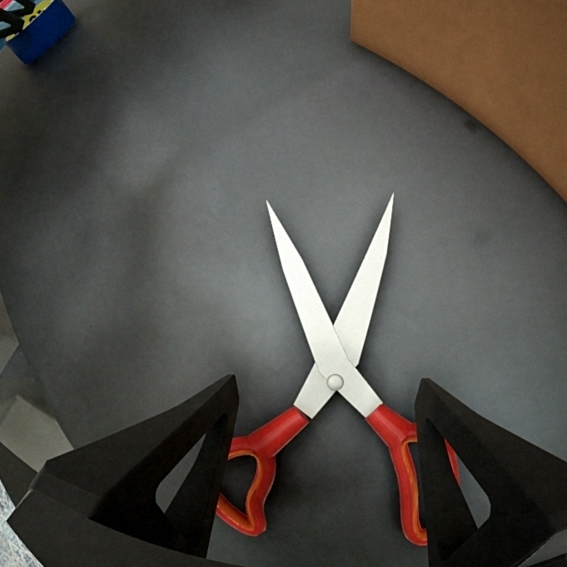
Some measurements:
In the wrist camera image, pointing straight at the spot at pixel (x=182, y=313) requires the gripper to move up.
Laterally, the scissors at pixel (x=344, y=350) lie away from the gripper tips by 6mm to the right.
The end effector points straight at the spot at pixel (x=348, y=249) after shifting 8mm to the right and 37mm up.
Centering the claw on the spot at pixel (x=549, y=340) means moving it 112mm to the right and 4mm up.
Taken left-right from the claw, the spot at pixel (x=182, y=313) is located 69mm to the left.
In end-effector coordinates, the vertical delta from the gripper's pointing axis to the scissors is 6mm up.
